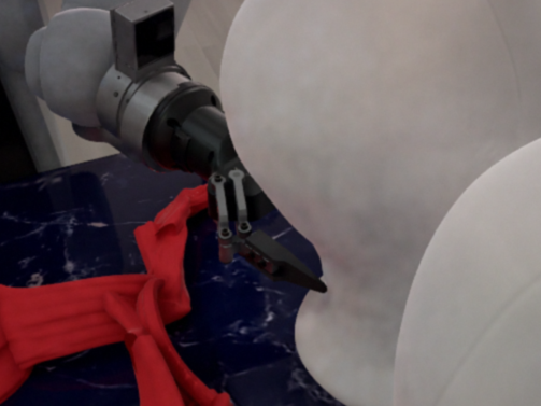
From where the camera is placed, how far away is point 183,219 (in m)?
0.673

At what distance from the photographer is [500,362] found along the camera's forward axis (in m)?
0.187

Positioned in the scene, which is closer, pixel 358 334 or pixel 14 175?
pixel 358 334

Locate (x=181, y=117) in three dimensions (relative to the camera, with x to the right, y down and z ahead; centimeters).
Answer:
(-6.5, -6.2, 57.3)

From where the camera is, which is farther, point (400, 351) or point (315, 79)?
point (315, 79)

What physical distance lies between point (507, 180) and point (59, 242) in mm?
564

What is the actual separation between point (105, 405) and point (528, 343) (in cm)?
41.8

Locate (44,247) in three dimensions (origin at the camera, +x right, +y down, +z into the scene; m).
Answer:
(-0.205, 0.040, 0.720)

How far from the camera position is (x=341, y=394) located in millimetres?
487

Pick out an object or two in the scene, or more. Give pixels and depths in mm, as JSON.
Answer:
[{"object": "red scarf", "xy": [29, 335], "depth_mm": 576}]

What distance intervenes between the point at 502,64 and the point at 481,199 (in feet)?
0.452

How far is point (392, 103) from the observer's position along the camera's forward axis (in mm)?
333

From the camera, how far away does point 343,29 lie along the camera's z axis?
1.095ft

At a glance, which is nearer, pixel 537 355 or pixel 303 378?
pixel 537 355

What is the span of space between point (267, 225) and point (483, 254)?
492mm

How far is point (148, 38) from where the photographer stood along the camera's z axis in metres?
0.567

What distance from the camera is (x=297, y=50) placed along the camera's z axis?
0.342 meters

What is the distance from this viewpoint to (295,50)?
0.343 meters
